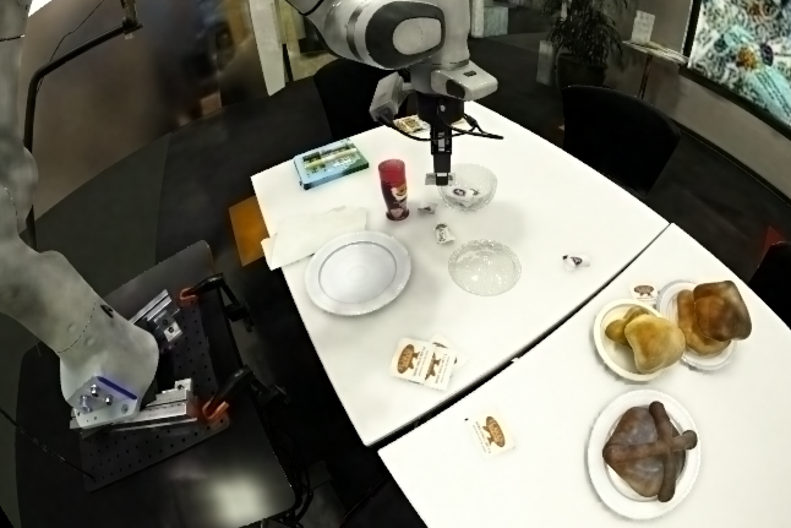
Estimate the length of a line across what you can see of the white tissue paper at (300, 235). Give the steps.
Actual size ≈ 23.0 cm
Edge pixels: (263, 250), (366, 209)
Apparent size = √((366 - 263)² + (250 - 209)²) = 111 px
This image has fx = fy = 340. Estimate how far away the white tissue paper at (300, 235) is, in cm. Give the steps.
Distance = focal length · actual size / apparent size = 340 · 23.0 / 111 = 70.5 cm
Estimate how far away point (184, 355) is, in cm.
45.5
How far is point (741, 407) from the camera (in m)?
0.34
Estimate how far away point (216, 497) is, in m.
0.32
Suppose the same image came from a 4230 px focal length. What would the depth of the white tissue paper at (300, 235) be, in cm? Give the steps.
Distance = focal length · actual size / apparent size = 4230 · 23.0 / 111 = 876.5 cm
